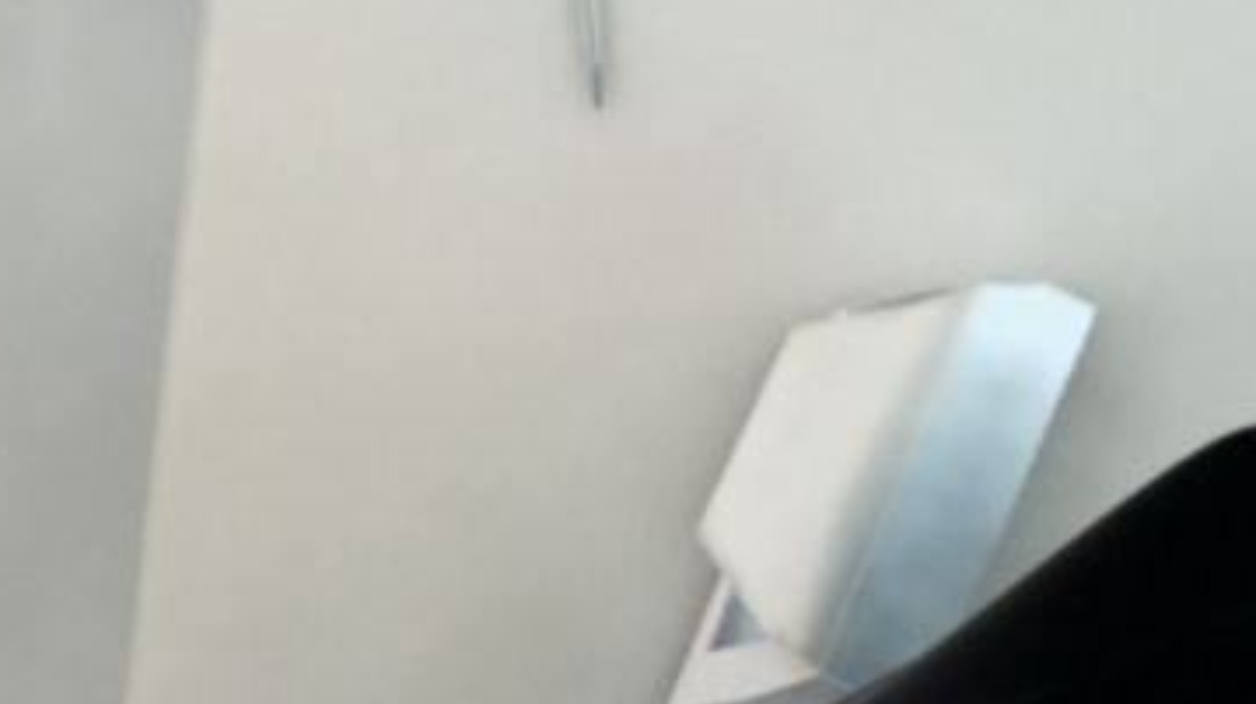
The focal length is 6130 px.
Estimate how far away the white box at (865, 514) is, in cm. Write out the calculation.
True size: about 8.4 cm
Edge pixels: (732, 452), (982, 569)
Size in pixels = sqrt((982 - 732)^2 + (569 - 452)^2) = 276 px
Distance = focal length * true size / size in pixels = 6130 * 8.4 / 276 = 186.6 cm
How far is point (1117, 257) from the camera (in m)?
1.889
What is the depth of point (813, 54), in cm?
192.4
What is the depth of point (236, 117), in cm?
190.4
